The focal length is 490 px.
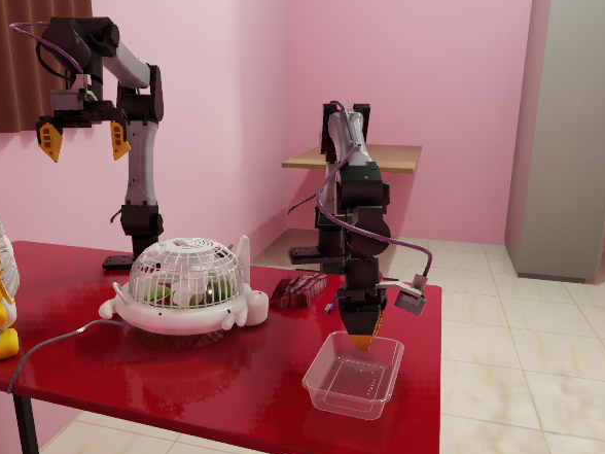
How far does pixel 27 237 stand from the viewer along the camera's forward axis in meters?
1.492

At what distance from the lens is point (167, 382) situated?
2.391ft

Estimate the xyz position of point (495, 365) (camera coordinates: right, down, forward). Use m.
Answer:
(0.826, 0.595, 2.127)

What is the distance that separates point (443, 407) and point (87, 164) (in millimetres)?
1567

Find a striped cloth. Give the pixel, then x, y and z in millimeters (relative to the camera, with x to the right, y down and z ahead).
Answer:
(284, 297), at (-36, 139, 979)

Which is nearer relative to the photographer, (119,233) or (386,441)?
(386,441)

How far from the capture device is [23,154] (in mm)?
1451

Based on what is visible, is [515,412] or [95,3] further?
[515,412]

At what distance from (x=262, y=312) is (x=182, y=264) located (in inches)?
6.68

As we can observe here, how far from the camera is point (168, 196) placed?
226.5 cm

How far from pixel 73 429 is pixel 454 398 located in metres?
1.388

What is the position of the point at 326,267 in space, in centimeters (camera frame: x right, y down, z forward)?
(6.2, 10.4, 127.7)

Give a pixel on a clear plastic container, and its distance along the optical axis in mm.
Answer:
(350,361), 784 mm

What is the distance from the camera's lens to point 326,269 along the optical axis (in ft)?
4.193

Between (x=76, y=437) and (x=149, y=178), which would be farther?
(x=76, y=437)

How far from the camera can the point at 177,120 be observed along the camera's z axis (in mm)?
2292

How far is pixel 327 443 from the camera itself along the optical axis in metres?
0.608

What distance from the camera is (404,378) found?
2.443ft

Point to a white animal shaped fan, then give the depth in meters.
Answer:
(209,303), 0.860 meters

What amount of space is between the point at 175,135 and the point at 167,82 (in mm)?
239
